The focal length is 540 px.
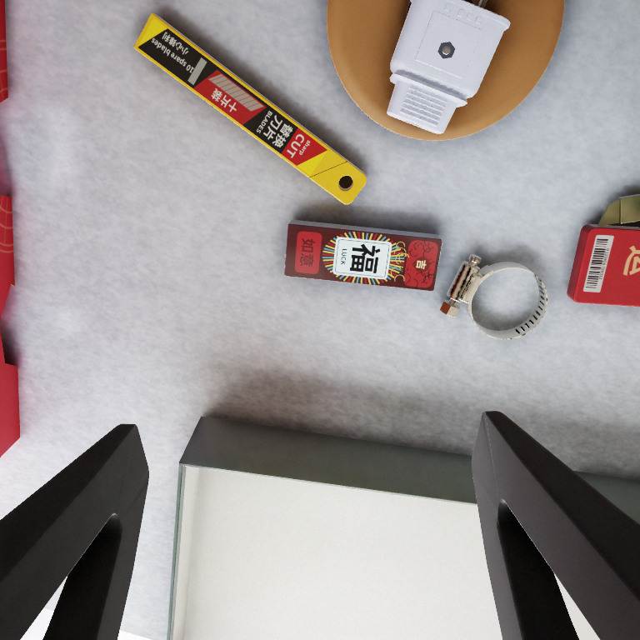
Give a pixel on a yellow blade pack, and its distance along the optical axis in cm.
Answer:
(222, 81), 21.6 cm

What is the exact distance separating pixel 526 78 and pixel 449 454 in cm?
17.6

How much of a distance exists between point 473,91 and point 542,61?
0.123ft

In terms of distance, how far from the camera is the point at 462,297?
0.788 ft

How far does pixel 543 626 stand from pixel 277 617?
0.286m

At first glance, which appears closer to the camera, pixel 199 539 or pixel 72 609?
pixel 72 609

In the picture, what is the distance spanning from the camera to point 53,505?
7.0 centimetres

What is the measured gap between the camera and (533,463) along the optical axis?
0.075 metres

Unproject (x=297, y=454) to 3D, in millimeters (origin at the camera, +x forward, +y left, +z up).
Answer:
(260, 11, -64)

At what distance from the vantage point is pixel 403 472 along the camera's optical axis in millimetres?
258

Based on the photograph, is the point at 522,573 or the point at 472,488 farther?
the point at 472,488

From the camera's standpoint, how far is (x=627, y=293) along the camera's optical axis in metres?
0.238

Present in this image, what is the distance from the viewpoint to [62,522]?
0.069m

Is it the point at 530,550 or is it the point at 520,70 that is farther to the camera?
the point at 520,70

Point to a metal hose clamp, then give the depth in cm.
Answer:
(467, 274), 23.7 cm

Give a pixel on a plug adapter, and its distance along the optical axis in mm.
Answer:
(448, 59), 180 mm

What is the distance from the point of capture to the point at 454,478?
0.260 metres

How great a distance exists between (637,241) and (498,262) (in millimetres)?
57

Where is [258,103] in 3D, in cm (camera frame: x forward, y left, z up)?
(21.8, 2.5, 8.7)

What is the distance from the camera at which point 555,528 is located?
67mm
